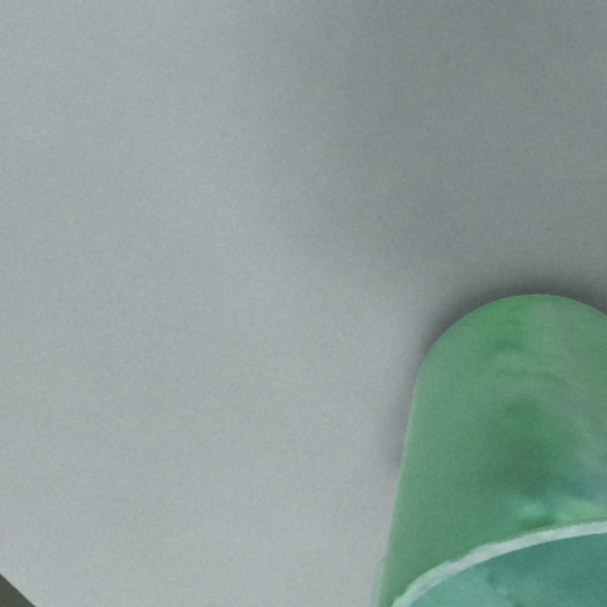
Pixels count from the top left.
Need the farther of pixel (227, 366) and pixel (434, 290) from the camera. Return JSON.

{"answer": "pixel (227, 366)"}

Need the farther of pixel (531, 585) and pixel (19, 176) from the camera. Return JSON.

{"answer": "pixel (19, 176)"}

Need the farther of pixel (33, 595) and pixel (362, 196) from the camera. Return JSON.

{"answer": "pixel (33, 595)"}

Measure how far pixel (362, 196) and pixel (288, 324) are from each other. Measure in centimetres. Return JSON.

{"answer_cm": 5.0}

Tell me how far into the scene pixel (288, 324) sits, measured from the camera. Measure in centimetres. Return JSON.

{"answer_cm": 18.7}

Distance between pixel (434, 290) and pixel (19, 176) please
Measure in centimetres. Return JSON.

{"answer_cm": 15.8}

